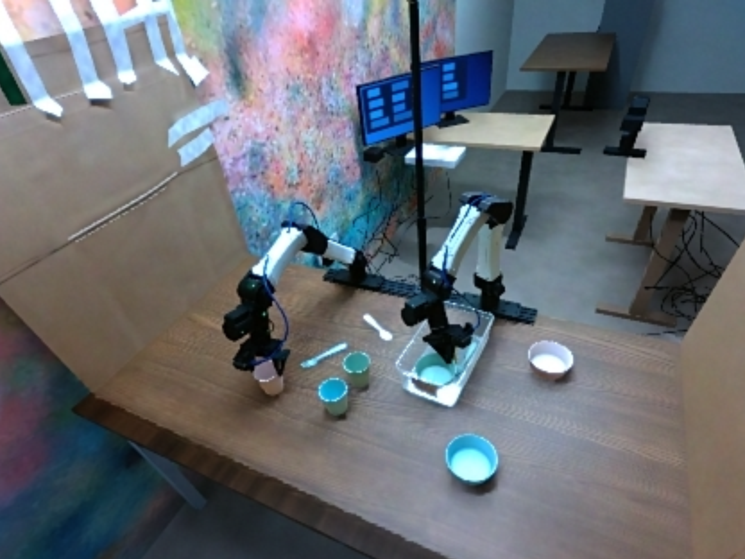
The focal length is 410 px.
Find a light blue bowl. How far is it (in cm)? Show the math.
Location: (477, 450)
Opposite edges: (460, 435), (483, 481)
Size in pixels = sqrt((483 - 460)^2 + (481 - 435)^2) = 51 px
True size ≈ 12.2 cm
Distance from the camera = focal length * true size / size in pixels = 410 * 12.2 / 51 = 98.1 cm
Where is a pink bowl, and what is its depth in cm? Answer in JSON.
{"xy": [554, 353], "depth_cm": 120.8}
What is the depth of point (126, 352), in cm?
136.7
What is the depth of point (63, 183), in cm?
108.5
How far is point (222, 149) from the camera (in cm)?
155.3
